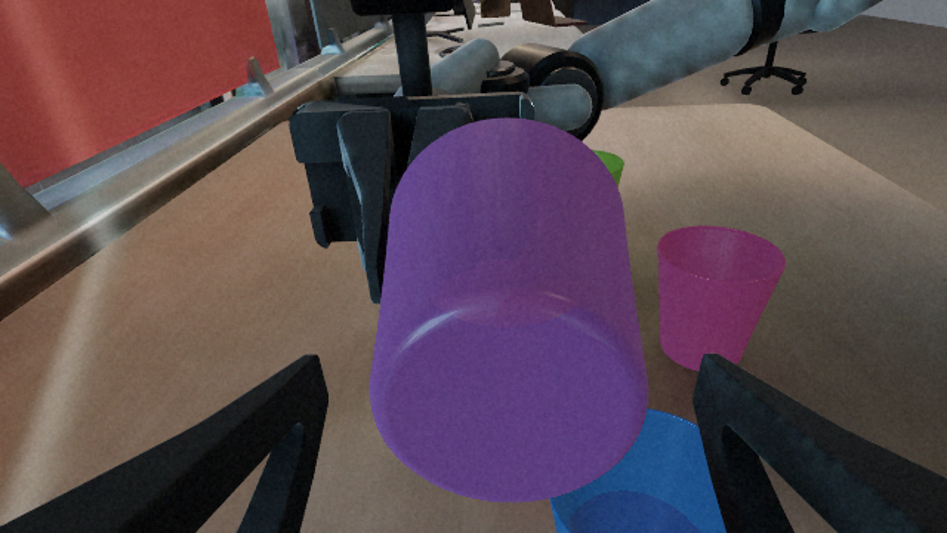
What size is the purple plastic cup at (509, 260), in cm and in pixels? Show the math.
Physical size ≈ 10.0 cm
Opposite edges: (509, 118), (509, 501)
Size in pixels = 501 - 118 = 383 px
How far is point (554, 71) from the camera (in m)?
0.323
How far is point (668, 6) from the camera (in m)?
0.347
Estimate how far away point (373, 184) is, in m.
0.171
